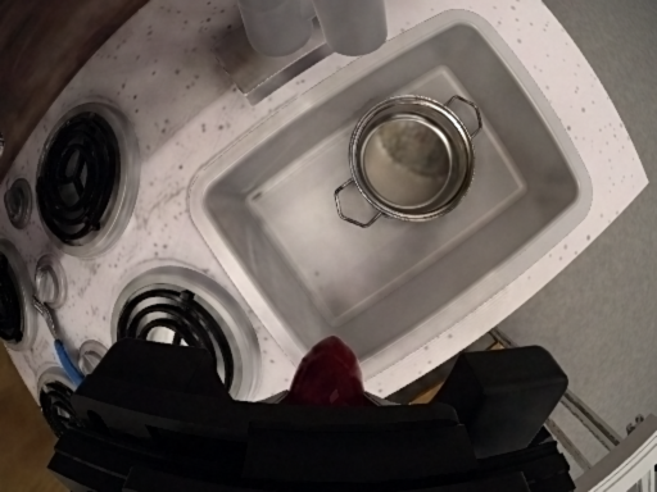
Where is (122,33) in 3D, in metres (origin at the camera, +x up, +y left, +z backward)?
(0.188, 0.182, -0.201)

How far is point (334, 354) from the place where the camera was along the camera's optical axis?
14.7 cm

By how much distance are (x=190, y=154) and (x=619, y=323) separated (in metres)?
1.289

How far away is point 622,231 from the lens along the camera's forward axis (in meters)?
0.748

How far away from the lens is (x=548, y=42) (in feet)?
0.581

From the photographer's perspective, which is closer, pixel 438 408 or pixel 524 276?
pixel 438 408

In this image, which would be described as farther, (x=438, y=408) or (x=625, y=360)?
(x=625, y=360)

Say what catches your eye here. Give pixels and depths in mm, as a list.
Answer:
- stove knob (48, 291): 219 mm
- blue-handled fork (76, 376): 219 mm
- silver metal pot (429, 141): 257 mm

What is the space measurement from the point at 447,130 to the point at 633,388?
1.423 meters

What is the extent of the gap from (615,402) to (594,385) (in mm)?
209

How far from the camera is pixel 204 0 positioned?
0.194m

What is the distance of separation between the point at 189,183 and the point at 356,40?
0.173 meters

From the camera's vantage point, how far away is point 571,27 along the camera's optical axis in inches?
27.10

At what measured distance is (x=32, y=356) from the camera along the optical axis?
0.807 feet

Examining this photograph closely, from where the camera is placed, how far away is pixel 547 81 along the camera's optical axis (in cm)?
18.2

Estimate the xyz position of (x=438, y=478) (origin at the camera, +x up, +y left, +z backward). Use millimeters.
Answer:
(-28, -13, -30)

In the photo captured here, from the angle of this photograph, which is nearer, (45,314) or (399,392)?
(45,314)

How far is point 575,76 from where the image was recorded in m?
0.178
